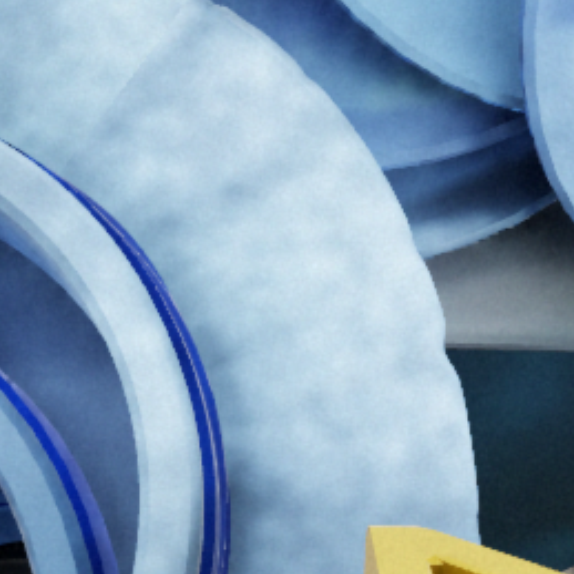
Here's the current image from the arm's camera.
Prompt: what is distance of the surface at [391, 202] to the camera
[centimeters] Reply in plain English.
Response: Relative to the camera, the surface at [391, 202] sits at a depth of 13.2cm.

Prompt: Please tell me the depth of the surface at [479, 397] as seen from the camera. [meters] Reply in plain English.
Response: Relative to the camera, the surface at [479, 397] sits at a depth of 0.247m.

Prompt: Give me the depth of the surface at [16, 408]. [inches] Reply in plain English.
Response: The z-distance from the camera to the surface at [16, 408] is 5.3in.

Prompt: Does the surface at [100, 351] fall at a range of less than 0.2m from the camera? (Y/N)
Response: Y

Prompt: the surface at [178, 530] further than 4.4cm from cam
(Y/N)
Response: Y

